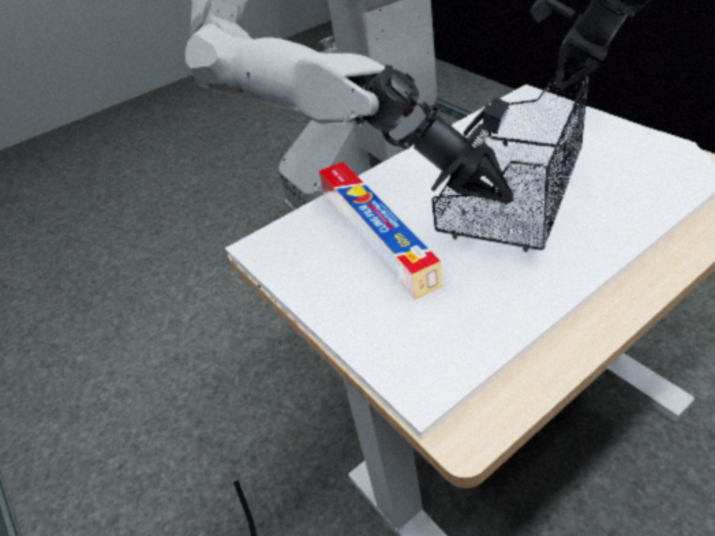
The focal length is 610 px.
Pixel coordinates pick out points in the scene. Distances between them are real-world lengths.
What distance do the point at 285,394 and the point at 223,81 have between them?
2.879 ft

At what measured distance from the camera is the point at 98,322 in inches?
77.08

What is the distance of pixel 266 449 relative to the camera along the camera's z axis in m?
1.518

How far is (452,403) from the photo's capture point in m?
0.762

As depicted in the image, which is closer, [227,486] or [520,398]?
[520,398]

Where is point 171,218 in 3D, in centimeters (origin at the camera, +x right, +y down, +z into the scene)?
(-69.7, -18.6, 233.0)

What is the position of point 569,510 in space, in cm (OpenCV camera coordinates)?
(45.2, 51.7, 128.4)

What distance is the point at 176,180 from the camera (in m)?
2.533

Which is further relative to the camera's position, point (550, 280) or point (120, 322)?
point (120, 322)

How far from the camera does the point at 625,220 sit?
3.169 ft

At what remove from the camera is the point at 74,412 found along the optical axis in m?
1.701

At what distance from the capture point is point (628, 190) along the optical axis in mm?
1022

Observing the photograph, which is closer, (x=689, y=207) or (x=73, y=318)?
(x=689, y=207)

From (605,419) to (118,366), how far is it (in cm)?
133.6

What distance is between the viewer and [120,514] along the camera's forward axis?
4.761 ft

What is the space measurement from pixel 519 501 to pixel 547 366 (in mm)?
644

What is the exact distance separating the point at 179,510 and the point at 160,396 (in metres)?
0.359

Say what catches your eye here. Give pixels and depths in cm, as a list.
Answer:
- black wire mesh basket (575, 138): 93.6 cm
